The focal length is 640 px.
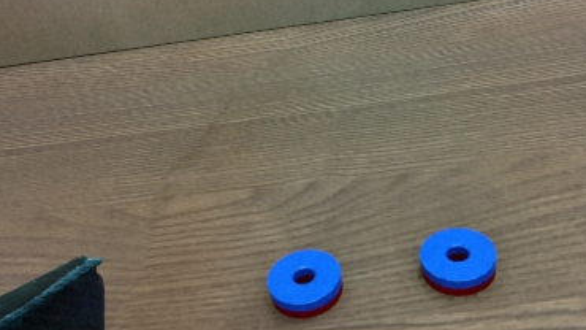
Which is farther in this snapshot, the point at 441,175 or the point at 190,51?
the point at 190,51

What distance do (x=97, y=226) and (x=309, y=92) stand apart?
194 millimetres

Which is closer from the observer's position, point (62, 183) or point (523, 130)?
point (523, 130)

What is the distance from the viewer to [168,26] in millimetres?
638

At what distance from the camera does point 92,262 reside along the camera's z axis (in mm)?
95

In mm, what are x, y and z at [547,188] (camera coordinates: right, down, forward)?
(148, 14, 369)

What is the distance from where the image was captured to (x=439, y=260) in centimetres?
32.1

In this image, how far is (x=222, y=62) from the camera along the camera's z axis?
0.591 metres

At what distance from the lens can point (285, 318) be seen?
12.82 inches

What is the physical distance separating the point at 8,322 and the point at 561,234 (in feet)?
1.044

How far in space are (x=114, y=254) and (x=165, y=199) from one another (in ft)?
0.176

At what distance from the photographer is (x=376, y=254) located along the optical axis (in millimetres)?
350

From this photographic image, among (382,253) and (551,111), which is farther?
(551,111)

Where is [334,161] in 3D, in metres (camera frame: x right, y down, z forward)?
(0.028, -0.003, 0.430)

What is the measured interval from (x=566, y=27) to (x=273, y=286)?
14.17 inches

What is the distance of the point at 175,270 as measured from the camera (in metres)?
0.370

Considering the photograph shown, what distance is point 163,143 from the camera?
0.489 metres
